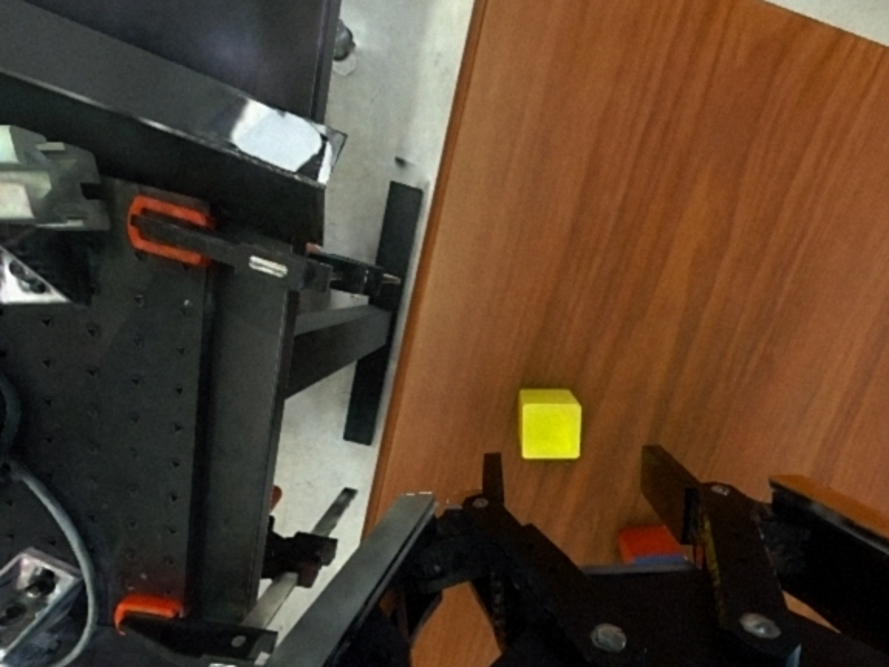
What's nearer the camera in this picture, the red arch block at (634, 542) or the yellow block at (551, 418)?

the yellow block

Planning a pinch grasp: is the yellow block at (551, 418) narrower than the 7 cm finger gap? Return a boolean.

true

